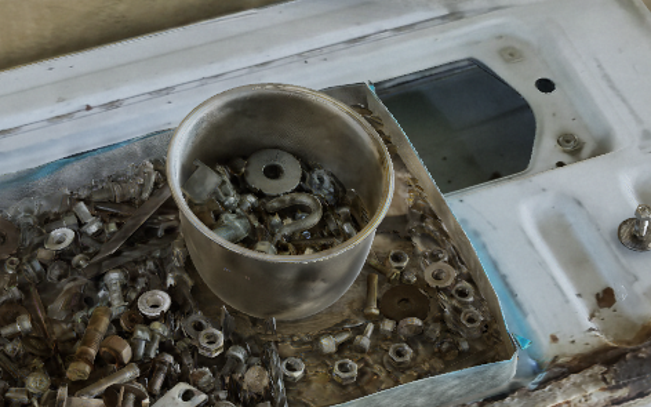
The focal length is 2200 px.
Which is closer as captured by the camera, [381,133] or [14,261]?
[14,261]

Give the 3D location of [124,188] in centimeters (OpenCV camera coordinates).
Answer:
(-13.0, -1.0, 142.9)

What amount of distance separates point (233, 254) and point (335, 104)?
0.422ft

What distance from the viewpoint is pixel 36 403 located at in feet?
4.313

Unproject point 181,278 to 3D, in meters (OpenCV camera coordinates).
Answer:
(-0.090, 0.047, 1.375)

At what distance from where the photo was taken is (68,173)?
1421 millimetres

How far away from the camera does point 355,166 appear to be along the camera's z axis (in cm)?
138.1

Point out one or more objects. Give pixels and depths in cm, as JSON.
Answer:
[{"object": "round container", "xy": [312, 137], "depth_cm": 138.9}]

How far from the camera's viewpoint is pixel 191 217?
1292mm

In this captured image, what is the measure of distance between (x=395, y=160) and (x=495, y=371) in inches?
7.96

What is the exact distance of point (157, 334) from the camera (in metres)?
1.351

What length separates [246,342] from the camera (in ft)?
4.432

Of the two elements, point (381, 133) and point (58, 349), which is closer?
point (58, 349)

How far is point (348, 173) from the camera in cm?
139.0

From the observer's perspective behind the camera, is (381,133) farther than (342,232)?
Yes

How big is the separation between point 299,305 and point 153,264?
4.34 inches

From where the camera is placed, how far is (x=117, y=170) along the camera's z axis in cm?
143.9
